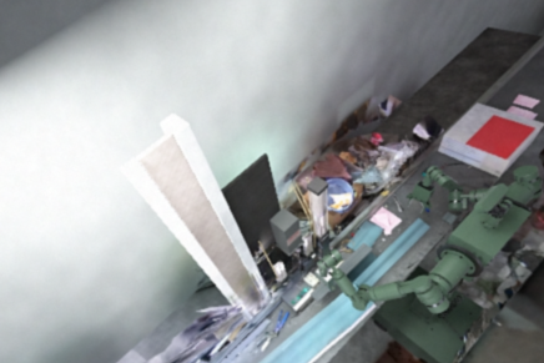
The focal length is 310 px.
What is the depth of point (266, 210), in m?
1.461
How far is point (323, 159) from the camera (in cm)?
221.8
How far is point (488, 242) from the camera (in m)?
1.335
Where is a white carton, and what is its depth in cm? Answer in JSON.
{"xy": [454, 137], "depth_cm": 214.8}
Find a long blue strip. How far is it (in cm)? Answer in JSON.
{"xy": [406, 241], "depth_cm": 197.6}
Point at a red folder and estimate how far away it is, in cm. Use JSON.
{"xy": [497, 129], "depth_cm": 208.5}
